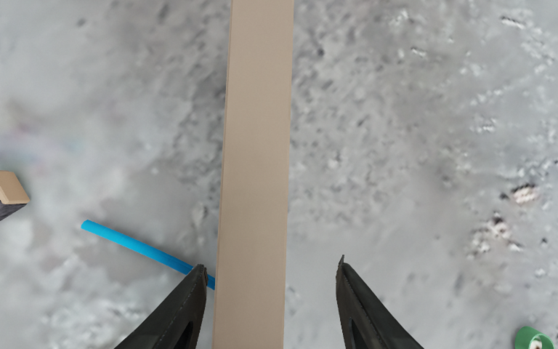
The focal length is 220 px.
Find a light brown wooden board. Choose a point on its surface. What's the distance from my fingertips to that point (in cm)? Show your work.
Where the fingertips would meet: pixel (272, 272), depth ≈ 9.7 cm
Light brown wooden board: pixel (252, 233), depth ≈ 6.3 cm
Forward = object depth - fingertip depth = 6.3 - 9.7 = -3.4 cm
Right of the fingertips ≈ -0.5 cm
Down from the fingertips ≈ -2.6 cm
Distance = sqrt(forward^2 + right^2 + down^2) = sqrt((-3.4)^2 + (-0.5)^2 + (-2.6)^2) = 4.3 cm
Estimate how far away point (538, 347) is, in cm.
22.2
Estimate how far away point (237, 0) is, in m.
0.069
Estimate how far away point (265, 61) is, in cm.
6.8
